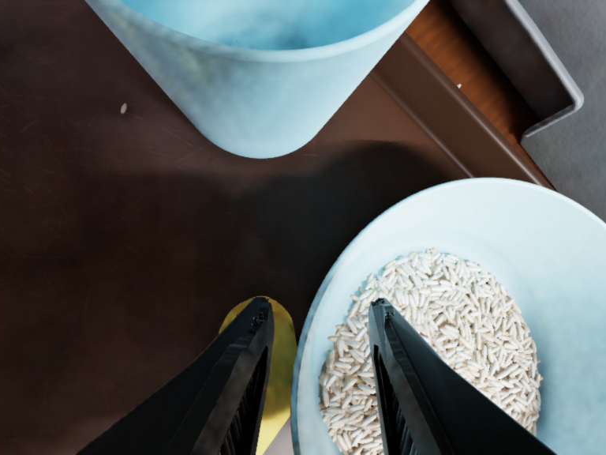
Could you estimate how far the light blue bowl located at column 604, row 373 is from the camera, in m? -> Approximately 0.114 metres.
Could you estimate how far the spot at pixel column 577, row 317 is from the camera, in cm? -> Depth: 12.1 centimetres.
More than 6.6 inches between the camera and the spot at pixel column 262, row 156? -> Nope.
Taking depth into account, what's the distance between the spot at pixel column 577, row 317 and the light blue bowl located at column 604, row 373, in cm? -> 2.0 centimetres or so.
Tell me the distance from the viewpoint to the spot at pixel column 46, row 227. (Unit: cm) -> It's about 12.3 centimetres away.
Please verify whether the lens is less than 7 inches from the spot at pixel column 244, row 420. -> Yep.
